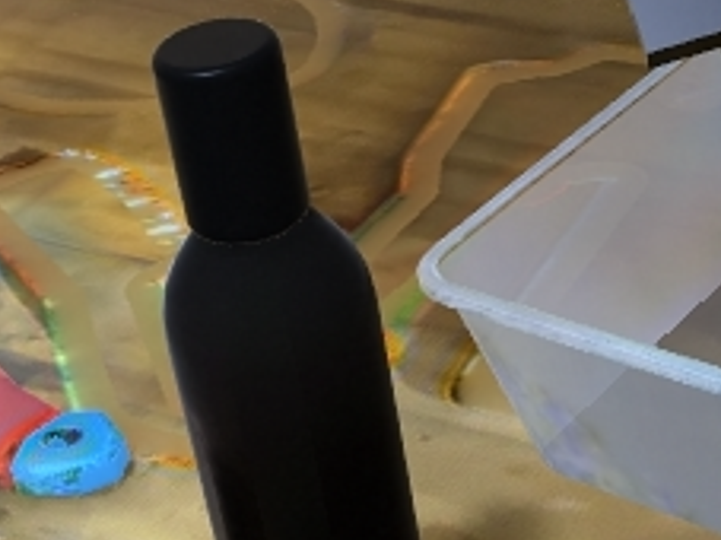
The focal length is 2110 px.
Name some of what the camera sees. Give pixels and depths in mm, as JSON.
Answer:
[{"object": "black bottle", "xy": [309, 446], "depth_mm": 352}]

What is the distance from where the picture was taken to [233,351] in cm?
34.2

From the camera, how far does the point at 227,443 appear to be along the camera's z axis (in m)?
0.35

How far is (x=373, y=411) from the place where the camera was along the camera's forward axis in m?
0.36

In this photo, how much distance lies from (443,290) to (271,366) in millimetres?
99

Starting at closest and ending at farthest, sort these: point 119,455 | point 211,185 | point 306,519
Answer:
1. point 211,185
2. point 306,519
3. point 119,455

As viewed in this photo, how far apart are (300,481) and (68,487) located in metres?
0.14

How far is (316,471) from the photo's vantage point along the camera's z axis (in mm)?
355

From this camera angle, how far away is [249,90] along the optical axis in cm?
32.7

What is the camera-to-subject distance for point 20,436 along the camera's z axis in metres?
0.49

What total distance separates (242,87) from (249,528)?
0.08 metres

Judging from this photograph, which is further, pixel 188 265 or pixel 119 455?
pixel 119 455

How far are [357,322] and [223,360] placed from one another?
0.076 ft

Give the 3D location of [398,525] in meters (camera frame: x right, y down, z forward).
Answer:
(0.007, 0.045, 0.372)

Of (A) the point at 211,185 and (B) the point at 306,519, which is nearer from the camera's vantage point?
(A) the point at 211,185

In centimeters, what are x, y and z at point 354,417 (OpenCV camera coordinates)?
(-0.1, 2.5, 35.4)

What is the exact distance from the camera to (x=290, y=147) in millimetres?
337

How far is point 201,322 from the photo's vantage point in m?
0.34
